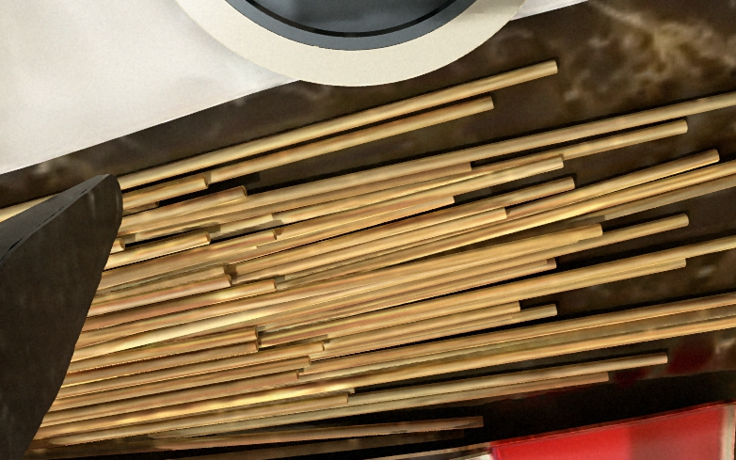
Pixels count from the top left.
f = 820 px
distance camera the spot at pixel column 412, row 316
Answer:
235 mm.
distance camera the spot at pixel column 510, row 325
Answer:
241 mm.
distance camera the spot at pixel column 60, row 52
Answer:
196 mm.
